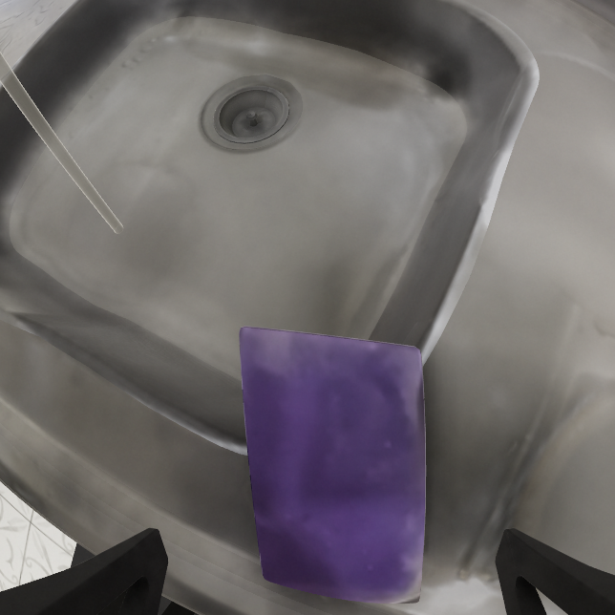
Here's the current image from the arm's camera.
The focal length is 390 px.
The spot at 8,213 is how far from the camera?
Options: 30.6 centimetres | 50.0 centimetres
30.6 centimetres

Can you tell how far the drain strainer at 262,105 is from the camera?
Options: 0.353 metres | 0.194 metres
0.353 metres

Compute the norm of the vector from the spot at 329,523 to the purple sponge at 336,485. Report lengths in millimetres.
17 millimetres.

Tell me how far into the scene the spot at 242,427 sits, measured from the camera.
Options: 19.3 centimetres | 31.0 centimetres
19.3 centimetres

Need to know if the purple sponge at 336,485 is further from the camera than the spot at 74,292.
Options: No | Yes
No

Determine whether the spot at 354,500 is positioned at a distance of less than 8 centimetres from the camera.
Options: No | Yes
No

